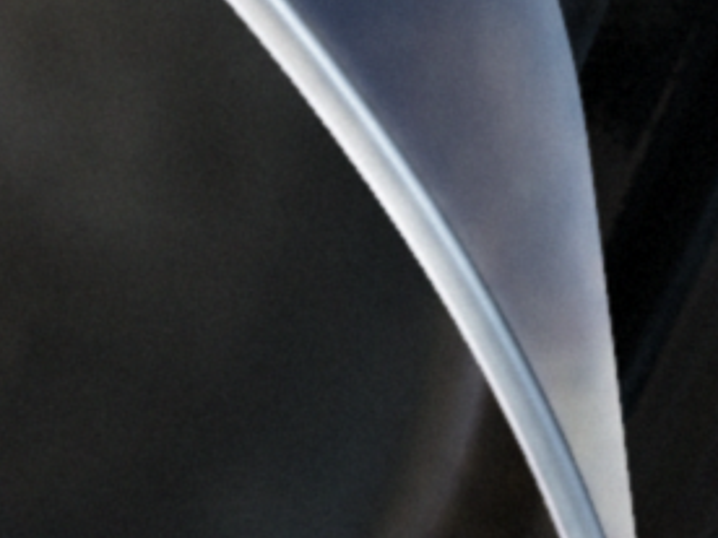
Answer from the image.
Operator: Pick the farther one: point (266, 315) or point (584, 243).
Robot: point (266, 315)
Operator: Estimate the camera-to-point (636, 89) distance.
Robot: roughly 7.7 in
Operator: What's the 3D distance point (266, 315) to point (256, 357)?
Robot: roughly 0.2 in
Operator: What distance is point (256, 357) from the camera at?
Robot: roughly 7.5 in
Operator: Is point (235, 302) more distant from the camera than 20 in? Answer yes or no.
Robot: no
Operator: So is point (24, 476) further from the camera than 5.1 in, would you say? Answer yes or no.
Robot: yes
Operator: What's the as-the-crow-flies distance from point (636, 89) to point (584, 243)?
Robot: roughly 3.1 in
